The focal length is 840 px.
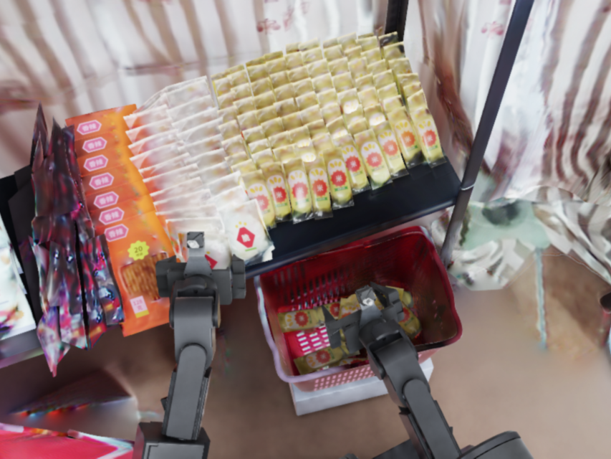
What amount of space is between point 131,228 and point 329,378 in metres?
0.476

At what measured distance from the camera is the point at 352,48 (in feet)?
5.334

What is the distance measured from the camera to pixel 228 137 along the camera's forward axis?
5.109 ft

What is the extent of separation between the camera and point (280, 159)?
5.059ft

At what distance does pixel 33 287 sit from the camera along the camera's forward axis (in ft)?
4.773

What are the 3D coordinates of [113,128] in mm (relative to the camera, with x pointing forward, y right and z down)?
(1624, -368, -195)

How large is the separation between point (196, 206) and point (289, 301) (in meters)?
0.381

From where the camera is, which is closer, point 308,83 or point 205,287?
point 205,287

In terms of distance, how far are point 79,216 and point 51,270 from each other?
0.398 feet

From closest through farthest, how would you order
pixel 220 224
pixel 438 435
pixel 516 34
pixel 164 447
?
pixel 516 34 → pixel 164 447 → pixel 438 435 → pixel 220 224

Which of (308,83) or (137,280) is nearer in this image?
(137,280)

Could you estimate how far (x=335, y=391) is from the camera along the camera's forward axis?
1749 mm

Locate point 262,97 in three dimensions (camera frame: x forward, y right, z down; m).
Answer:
(1.584, -0.081, -0.247)

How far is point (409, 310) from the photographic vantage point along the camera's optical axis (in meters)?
1.780

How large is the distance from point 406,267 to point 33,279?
0.753 m

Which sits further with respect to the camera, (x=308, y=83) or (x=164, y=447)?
(x=308, y=83)

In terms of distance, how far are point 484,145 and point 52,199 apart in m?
0.747

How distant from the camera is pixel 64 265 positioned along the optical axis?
4.682 ft

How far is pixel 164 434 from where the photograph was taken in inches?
51.25

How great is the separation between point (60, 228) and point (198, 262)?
0.902ft

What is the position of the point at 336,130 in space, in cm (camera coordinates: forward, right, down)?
(157.8, 5.8, -18.4)

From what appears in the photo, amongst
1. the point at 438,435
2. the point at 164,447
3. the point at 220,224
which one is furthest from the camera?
the point at 220,224

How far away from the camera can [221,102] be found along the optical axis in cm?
158.8
